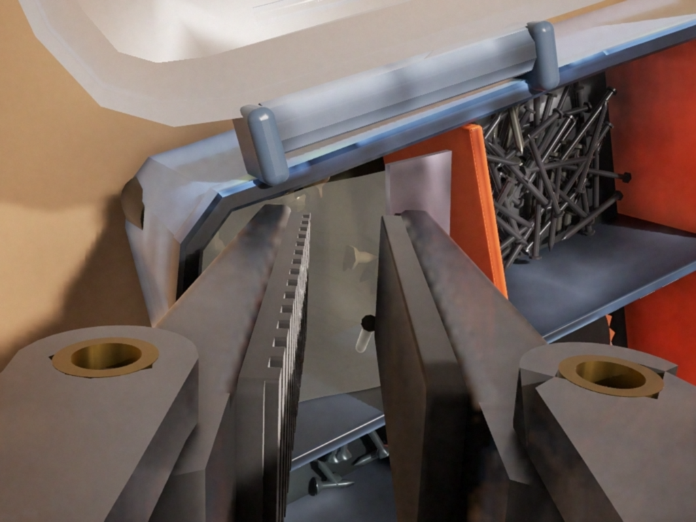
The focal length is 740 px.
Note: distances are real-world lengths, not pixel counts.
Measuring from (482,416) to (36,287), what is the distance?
12.5 cm

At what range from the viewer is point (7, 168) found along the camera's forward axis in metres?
0.14

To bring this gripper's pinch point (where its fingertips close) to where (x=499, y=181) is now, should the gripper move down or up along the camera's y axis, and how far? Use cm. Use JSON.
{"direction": "up", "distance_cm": 2.0}

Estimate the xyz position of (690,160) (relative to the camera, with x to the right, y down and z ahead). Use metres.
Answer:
(0.073, -0.021, 0.159)

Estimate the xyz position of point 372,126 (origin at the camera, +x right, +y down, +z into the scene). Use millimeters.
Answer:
(4, -22, 122)

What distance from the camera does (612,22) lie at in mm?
164

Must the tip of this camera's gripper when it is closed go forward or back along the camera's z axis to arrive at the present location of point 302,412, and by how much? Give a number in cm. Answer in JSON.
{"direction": "forward", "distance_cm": 1.9}

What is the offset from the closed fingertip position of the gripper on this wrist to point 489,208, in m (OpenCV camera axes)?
(0.025, -0.012, 0.011)

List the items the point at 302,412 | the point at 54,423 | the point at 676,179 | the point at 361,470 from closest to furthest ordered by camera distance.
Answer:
the point at 54,423 → the point at 302,412 → the point at 676,179 → the point at 361,470

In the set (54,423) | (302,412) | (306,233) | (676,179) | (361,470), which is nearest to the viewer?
(54,423)

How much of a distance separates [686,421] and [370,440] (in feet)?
0.52

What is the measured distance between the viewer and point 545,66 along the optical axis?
11.9 centimetres

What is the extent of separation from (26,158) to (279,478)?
107mm

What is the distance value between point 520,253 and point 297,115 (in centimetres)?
8.2

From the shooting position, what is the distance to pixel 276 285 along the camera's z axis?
7.7cm

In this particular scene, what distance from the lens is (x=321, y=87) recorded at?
0.11 m

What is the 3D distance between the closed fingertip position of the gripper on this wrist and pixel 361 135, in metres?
0.02

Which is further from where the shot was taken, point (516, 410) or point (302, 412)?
point (302, 412)

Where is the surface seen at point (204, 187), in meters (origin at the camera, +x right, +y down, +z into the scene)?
(-0.022, -0.011, 0.112)

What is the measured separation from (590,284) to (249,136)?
0.09 m

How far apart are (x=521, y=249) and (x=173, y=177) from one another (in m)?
0.08

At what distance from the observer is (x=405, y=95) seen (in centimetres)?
11.0

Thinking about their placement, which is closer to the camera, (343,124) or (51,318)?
(343,124)

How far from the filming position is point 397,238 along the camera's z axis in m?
0.10

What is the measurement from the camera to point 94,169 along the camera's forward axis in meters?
0.15

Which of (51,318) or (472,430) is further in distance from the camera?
(51,318)

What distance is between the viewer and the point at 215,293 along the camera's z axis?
0.07m
